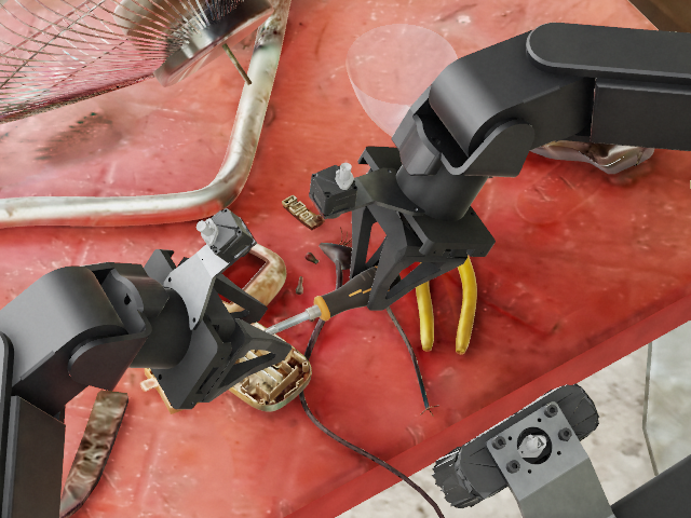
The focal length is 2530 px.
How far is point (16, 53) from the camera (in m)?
2.167
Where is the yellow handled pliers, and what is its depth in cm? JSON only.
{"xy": [466, 280], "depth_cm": 199.4}
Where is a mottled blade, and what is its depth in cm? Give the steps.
Location: (114, 408)
Edge pixels: (77, 449), (107, 460)
Size in the image = √((107 - 77)² + (460 - 449)²) = 32 px
Physical size ≈ 2.4 cm
Depth = focal length × physical size / size in the image = 2530 × 2.4 / 32 = 189.8 cm
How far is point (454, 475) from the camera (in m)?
1.383
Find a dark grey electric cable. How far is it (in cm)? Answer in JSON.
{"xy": [410, 484], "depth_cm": 189.3}
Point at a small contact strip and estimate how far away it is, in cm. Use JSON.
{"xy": [306, 219], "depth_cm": 204.0}
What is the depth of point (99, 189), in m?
2.068
